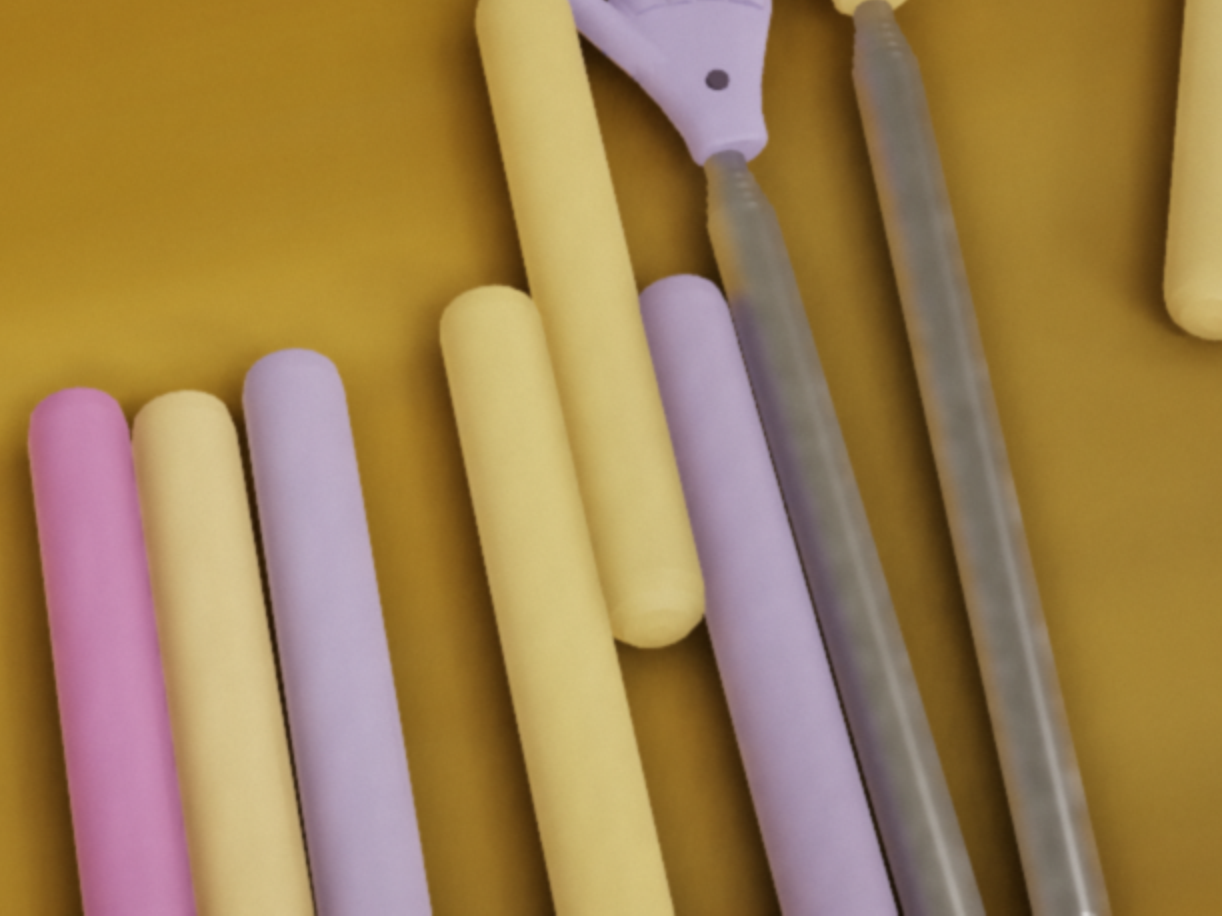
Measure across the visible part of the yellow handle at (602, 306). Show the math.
Actual size ≈ 1.2 cm
Edge pixels: (542, 321), (637, 299)
Size in the image = √((637 - 542)² + (321 - 299)²) = 98 px
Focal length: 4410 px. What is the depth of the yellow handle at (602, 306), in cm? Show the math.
Depth = focal length · actual size / size in the image = 4410 · 1.2 / 98 = 54.0 cm
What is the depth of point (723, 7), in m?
0.594
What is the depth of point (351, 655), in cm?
52.6
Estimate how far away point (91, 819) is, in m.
0.514
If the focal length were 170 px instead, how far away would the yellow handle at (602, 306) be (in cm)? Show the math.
Depth = focal length · actual size / size in the image = 170 · 1.2 / 98 = 2.1 cm
